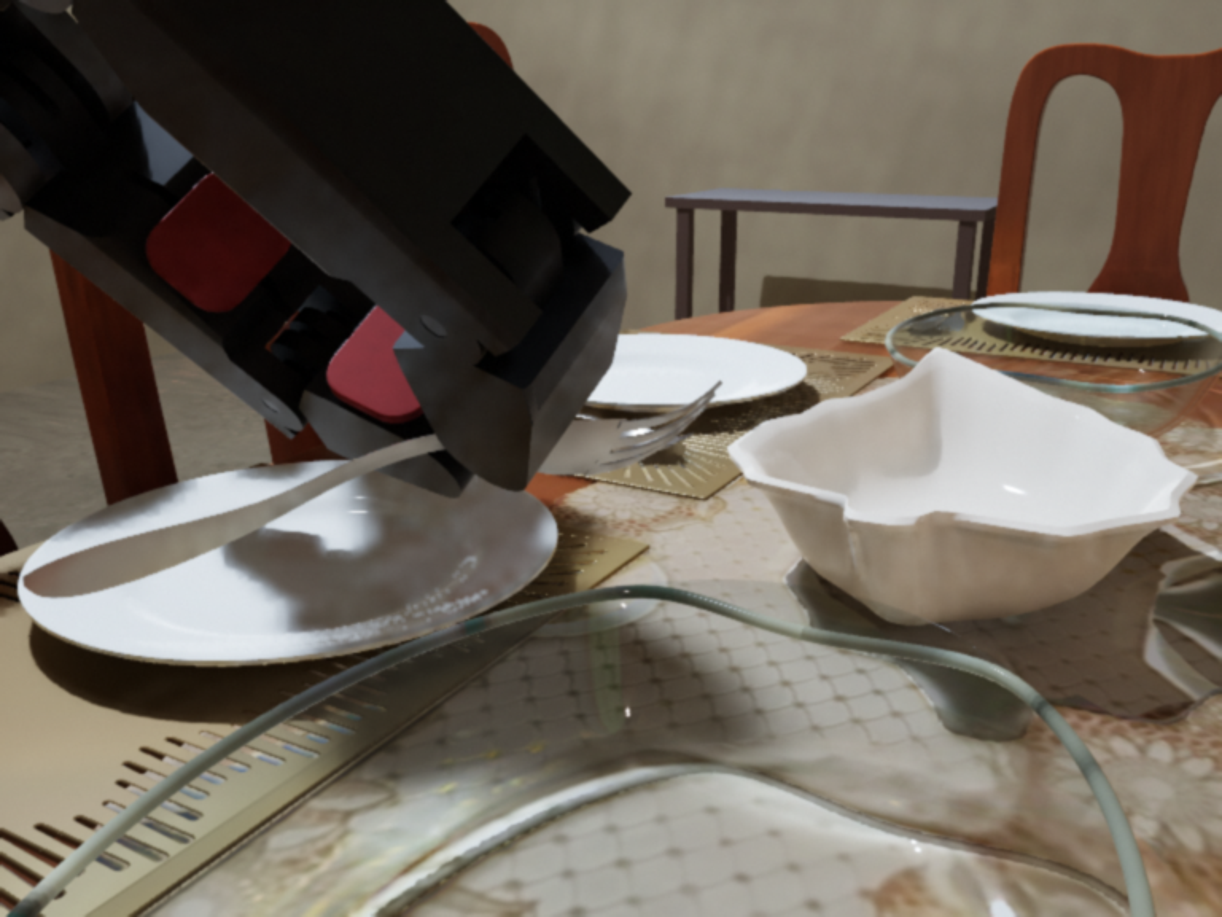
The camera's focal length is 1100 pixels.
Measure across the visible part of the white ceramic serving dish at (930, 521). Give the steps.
Physical size ≈ 19.9 cm
Edge pixels: (771, 419), (1118, 562)
Apparent size = √((1118 − 771)² + (562 − 419)²) = 375 px
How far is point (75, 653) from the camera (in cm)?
49.3
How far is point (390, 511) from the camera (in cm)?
64.1
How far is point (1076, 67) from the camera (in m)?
1.366
